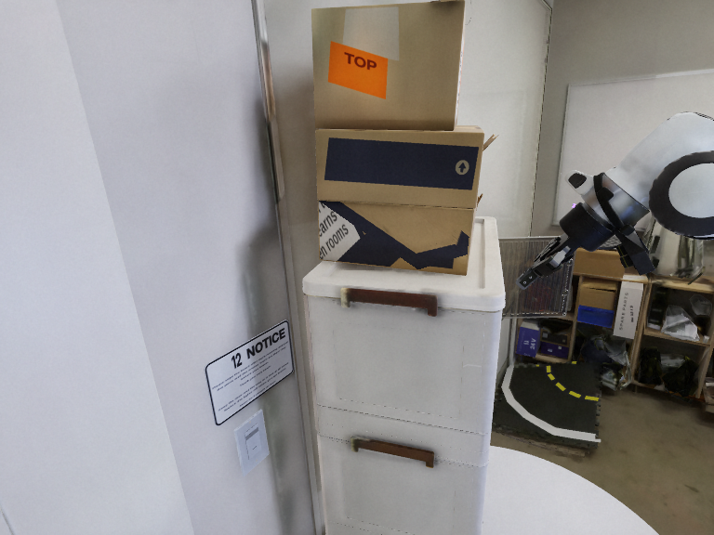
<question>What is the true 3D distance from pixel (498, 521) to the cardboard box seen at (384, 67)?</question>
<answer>About 116.5 cm.</answer>
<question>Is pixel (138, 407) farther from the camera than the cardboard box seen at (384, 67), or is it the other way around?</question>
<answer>The cardboard box seen at (384, 67).</answer>
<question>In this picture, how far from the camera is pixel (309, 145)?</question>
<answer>About 81.5 cm.</answer>
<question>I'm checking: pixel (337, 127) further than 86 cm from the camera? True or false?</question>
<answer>False.</answer>
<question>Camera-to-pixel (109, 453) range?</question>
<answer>About 42.5 cm.</answer>
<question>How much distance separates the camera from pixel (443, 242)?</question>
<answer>About 60.7 cm.</answer>
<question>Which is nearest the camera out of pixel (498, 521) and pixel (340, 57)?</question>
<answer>Pixel (340, 57).</answer>
